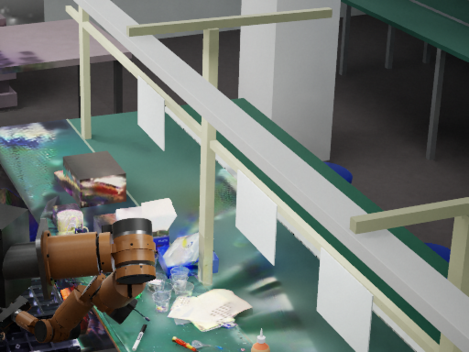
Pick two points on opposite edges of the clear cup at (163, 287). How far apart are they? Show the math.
True size ≈ 6.7 cm
Endpoints: (154, 285), (172, 289)
Size in the image = sqrt((172 - 154)^2 + (289 - 285)^2) = 18 px
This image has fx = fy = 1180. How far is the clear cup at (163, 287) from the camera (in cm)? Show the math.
Depth = focal length * true size / size in the image = 1180 * 6.7 / 18 = 439.2 cm
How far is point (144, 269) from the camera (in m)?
3.52
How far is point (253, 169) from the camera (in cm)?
536.5
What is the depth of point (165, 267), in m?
4.42
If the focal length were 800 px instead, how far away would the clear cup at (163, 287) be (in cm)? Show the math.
Depth = focal length * true size / size in the image = 800 * 6.7 / 18 = 297.8 cm
